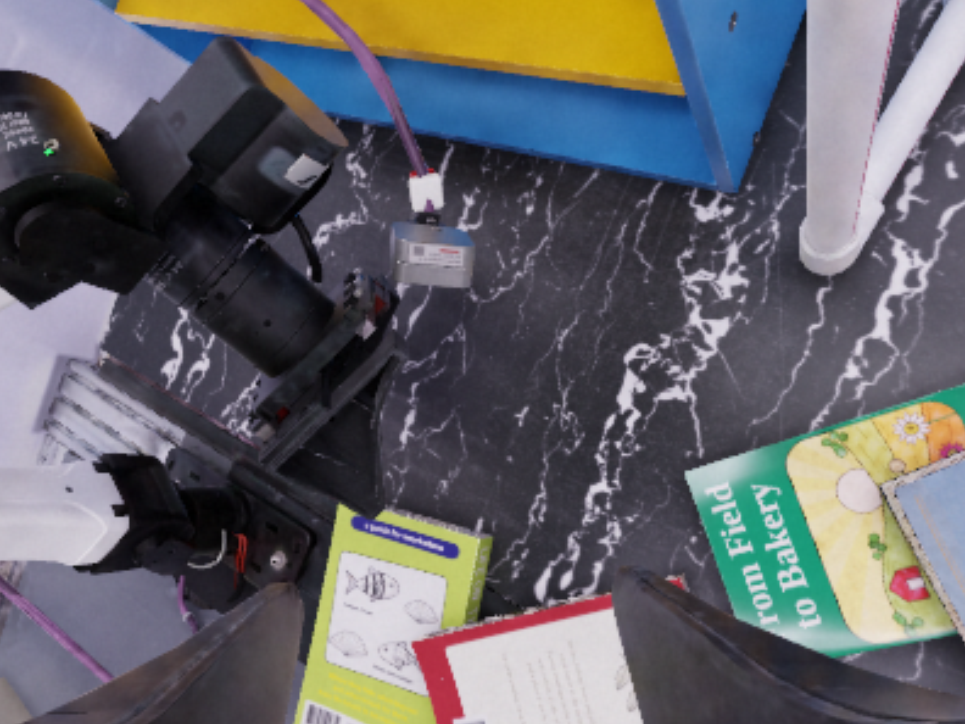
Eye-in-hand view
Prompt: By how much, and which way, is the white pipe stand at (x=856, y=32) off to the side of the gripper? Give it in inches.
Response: Around 4.9 inches right.

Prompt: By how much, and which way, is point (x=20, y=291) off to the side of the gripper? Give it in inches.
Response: Around 7.1 inches left.

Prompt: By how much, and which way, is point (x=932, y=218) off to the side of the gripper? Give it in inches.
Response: Around 11.8 inches right.

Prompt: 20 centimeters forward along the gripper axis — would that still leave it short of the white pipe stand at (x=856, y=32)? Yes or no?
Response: no

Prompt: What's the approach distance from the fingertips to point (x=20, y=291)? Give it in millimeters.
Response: Still 179 millimeters.

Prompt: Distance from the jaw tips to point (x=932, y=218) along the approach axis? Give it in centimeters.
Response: Roughly 29.6 centimeters.

